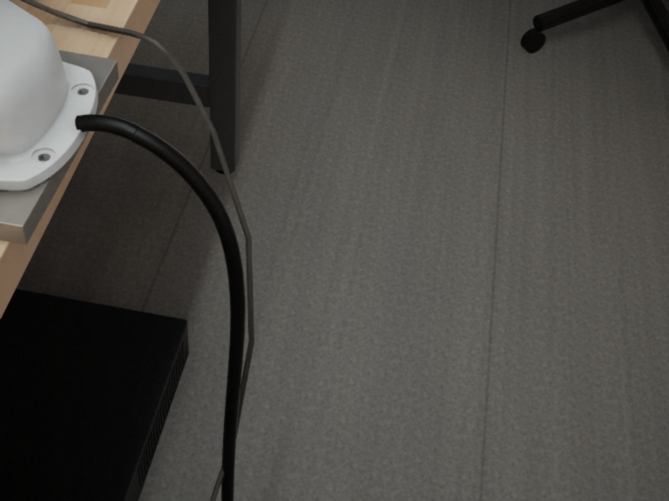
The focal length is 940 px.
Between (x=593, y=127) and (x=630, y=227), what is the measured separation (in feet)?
1.025

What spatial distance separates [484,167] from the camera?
1.946 m

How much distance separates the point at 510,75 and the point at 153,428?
1.247 meters

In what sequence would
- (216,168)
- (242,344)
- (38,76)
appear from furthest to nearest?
(216,168)
(242,344)
(38,76)

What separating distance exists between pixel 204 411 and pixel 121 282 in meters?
0.312

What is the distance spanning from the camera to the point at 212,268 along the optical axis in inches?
66.50

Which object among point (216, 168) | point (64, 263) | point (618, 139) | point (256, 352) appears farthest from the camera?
point (618, 139)

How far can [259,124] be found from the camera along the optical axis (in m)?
1.980

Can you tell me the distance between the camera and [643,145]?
80.35 inches

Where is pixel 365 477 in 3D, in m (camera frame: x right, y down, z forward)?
(0.047, 0.345, 1.423)

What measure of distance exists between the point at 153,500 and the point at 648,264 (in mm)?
1020

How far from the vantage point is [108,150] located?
188.5 cm

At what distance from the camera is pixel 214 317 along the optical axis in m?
1.612

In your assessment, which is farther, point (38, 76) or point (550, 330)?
point (550, 330)

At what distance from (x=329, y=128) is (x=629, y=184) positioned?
2.092 ft

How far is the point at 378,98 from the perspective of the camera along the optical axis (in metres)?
2.077

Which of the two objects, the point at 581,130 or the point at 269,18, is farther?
the point at 269,18

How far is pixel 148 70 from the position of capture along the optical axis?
1732 millimetres

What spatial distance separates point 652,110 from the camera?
2.134m

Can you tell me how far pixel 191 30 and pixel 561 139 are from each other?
2.923 feet

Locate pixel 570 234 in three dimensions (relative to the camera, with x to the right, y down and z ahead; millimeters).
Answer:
(461, -32, 1829)

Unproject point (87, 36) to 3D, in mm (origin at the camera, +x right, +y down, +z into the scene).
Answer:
(-216, -188, 819)
